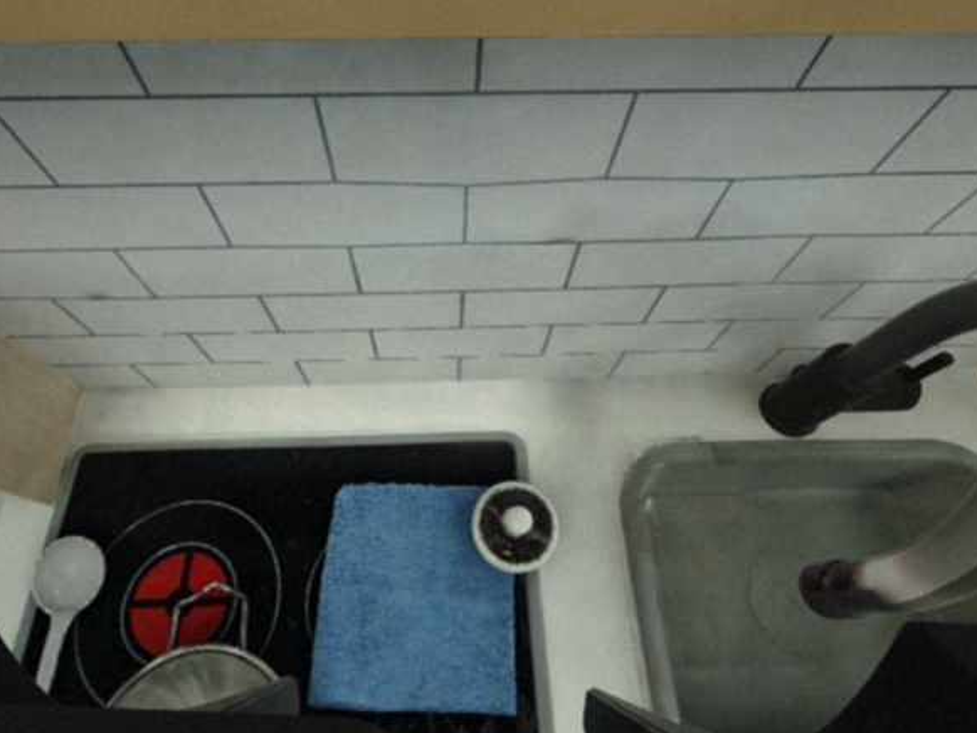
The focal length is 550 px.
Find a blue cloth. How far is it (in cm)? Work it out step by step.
Location: (389, 641)
Edge pixels: (319, 594), (514, 601)
Size in the image = √((514 − 319)² + (601 − 594)²) = 195 px
Actual size ≈ 10.3 cm
Distance = focal length × actual size / size in the image = 550 × 10.3 / 195 = 29.1 cm
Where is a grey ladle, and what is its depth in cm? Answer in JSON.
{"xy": [73, 574], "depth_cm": 30.4}
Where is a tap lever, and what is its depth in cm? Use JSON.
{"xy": [915, 389], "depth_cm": 31.2}
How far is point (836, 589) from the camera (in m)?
0.22
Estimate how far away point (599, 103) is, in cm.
17.5
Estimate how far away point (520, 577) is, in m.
0.31
